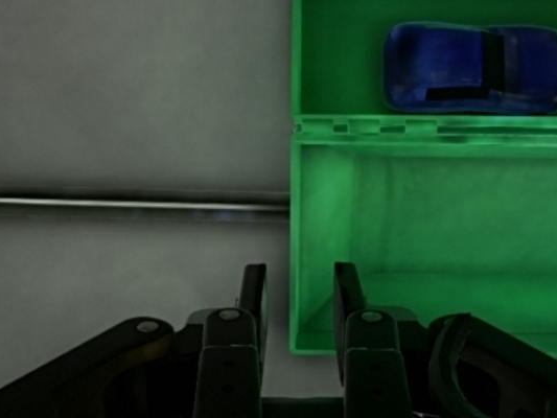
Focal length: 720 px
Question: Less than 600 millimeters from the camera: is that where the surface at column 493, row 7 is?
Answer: Yes.

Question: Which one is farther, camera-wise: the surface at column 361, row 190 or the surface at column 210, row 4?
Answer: surface at column 210, row 4

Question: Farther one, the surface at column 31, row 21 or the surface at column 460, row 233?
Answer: surface at column 31, row 21

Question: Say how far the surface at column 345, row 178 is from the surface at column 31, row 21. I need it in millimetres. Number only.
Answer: 141

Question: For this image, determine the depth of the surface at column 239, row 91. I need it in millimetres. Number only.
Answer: 271

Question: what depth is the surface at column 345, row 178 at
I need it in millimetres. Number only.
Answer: 231

